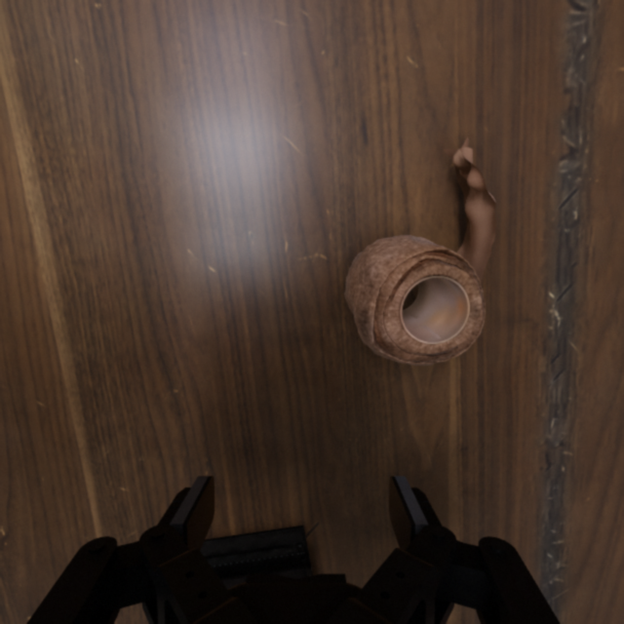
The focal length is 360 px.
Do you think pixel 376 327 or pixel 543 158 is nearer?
pixel 376 327

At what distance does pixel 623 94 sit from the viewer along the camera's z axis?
225mm

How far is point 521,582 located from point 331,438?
0.170m

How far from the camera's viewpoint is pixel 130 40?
21.6 cm

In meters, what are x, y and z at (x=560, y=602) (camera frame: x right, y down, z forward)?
(0.210, 0.246, 0.302)

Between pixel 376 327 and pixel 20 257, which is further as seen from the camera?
pixel 20 257

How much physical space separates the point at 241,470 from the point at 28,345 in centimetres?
17.8

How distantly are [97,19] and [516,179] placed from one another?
0.916ft

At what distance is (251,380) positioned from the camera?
260 millimetres

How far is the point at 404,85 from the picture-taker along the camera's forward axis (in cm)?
22.3

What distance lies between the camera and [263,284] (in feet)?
0.808

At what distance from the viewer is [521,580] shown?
0.355 ft

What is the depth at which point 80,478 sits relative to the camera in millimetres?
274

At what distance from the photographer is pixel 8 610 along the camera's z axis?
0.975 ft

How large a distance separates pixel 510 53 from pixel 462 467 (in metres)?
0.286

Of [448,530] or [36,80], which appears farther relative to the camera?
[36,80]

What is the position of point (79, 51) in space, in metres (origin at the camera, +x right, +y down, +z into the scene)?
(-0.142, -0.159, 0.217)
